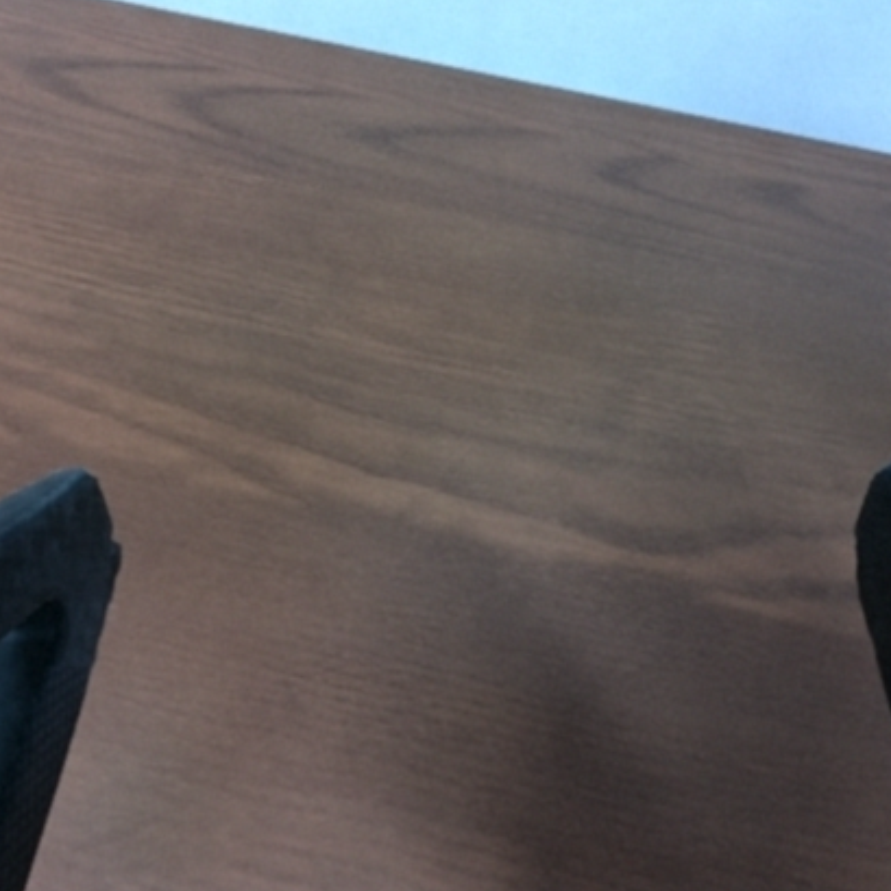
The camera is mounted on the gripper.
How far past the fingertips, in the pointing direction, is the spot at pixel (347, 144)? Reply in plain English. Measured along the approach axis, the fingertips are short of the spot at pixel (347, 144) by 377 mm.
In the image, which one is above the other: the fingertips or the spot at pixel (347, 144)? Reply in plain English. In the image, the spot at pixel (347, 144) is above the fingertips.
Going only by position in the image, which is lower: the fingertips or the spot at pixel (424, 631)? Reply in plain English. The spot at pixel (424, 631) is lower in the image.
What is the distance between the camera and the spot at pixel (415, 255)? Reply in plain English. Measured from the camera, the spot at pixel (415, 255) is 397 mm away.
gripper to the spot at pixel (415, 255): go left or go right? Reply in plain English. To reach the spot at pixel (415, 255), the hand has to go left.
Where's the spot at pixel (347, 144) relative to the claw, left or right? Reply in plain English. In this image, the spot at pixel (347, 144) sits on the gripper's left.
